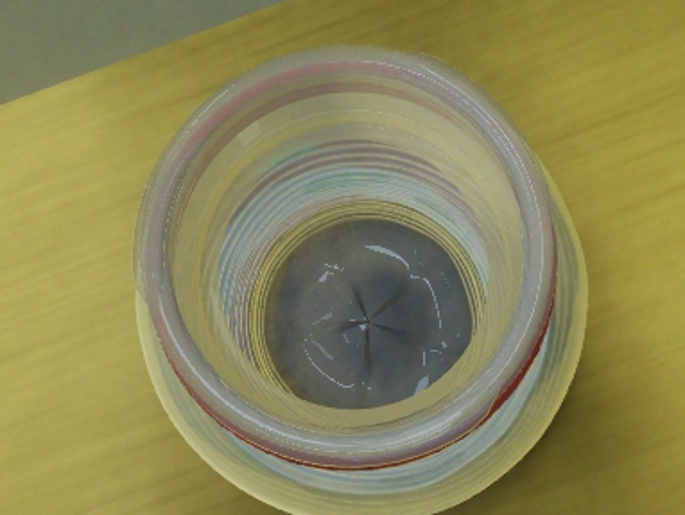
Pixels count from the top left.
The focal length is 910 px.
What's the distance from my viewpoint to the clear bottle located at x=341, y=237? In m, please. 0.281
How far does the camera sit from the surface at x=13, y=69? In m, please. 0.142
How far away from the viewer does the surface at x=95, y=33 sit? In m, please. 0.140
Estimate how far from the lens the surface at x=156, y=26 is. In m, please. 0.146
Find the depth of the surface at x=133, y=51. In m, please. 0.152
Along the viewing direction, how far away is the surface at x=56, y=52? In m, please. 0.142
